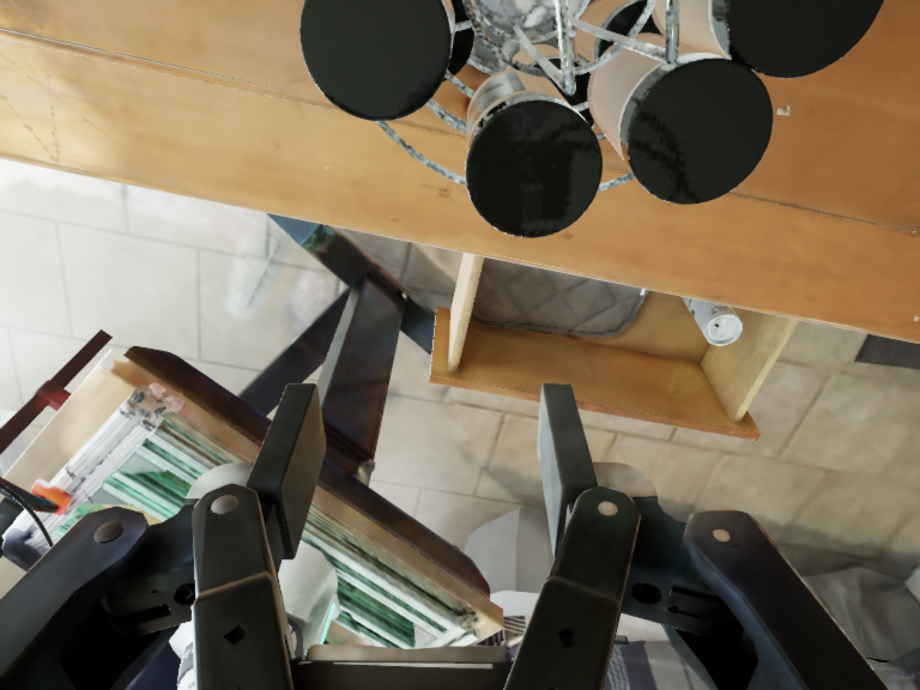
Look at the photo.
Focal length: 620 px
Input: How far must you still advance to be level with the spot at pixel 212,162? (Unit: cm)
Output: roughly 31cm
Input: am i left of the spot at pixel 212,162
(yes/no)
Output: no
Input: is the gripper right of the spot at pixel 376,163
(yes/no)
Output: yes
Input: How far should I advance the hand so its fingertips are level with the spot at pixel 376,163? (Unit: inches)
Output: roughly 12in
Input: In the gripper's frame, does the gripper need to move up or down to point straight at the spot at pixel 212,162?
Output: down
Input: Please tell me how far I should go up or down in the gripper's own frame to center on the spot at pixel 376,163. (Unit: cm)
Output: 2cm down
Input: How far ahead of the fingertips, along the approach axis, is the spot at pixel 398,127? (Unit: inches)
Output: roughly 12in
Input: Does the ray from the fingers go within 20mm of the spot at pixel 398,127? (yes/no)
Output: no
